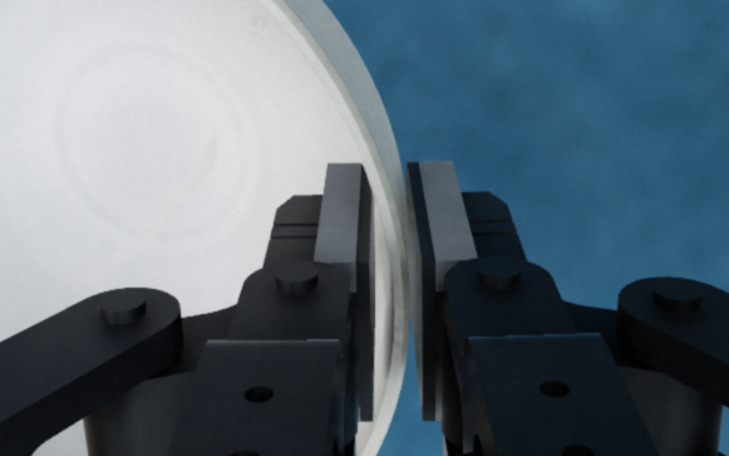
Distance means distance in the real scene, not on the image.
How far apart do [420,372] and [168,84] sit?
0.084 metres

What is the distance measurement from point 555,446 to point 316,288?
0.138 feet

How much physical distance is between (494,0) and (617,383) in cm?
19.6

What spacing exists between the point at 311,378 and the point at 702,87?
0.209m

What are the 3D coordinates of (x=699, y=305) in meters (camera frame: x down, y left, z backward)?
(0.008, -0.035, -0.112)

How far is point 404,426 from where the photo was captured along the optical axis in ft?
1.074

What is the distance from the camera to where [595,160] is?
0.935ft

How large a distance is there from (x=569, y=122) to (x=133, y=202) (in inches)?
5.00

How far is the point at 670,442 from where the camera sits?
0.371 ft

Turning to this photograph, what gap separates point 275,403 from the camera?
3.48 inches

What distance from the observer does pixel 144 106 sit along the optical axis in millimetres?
196

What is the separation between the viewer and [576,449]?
0.082 m

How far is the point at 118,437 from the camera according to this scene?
113 mm

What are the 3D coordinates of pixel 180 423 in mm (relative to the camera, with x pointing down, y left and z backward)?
(16, 15, -86)

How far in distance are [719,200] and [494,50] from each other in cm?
7.2

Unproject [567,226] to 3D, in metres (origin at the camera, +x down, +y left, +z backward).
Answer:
(0.000, -0.055, -0.294)

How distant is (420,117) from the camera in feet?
0.944

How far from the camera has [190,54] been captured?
0.188 metres

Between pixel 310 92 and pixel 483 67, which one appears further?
pixel 483 67
